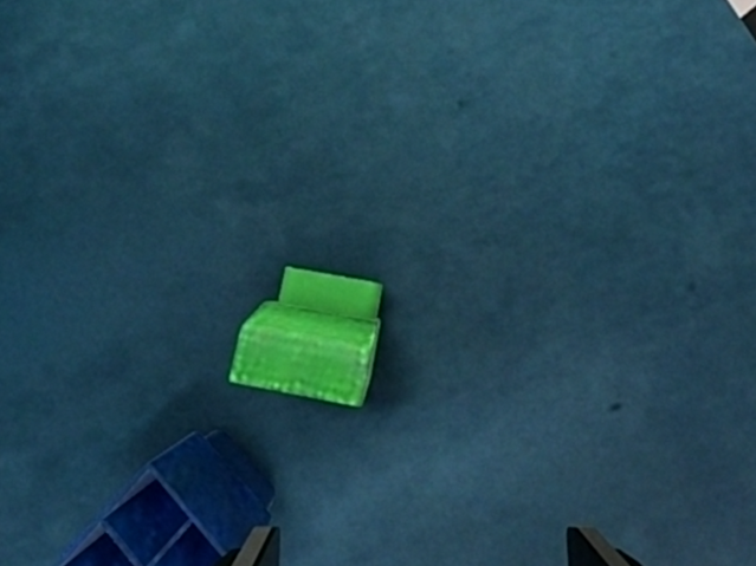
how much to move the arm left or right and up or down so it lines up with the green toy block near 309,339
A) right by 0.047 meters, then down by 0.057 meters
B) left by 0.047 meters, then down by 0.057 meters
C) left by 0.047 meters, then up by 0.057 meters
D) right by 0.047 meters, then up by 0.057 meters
C
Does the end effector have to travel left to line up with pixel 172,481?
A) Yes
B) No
A
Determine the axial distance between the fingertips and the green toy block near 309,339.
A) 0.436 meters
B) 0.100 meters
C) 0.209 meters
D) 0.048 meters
D
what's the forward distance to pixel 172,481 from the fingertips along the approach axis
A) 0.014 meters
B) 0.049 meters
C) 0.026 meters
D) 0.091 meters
B
